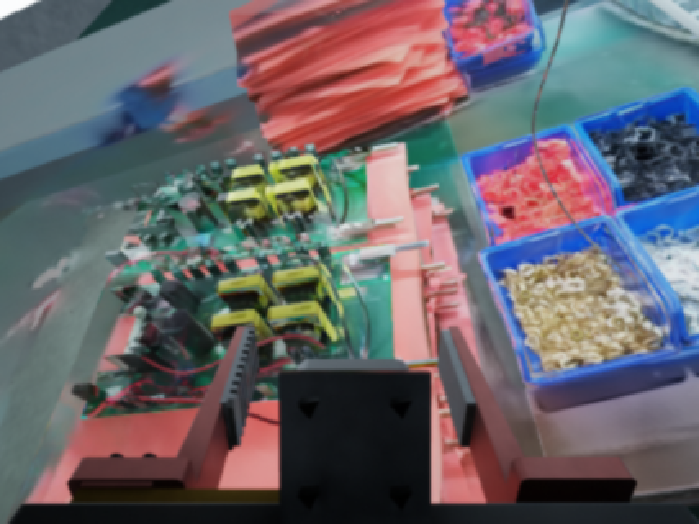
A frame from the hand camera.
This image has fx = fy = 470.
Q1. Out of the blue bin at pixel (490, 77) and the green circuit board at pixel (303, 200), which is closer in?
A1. That's the green circuit board.

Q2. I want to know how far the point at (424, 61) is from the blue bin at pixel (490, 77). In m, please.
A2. ~0.12 m

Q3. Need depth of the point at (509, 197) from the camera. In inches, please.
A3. Estimated at 20 in.

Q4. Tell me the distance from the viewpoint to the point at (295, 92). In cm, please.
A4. The point at (295, 92) sits about 66 cm away.

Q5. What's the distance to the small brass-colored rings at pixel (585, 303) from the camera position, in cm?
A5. Approximately 42 cm.

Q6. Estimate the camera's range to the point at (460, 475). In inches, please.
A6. Its depth is about 14 in.

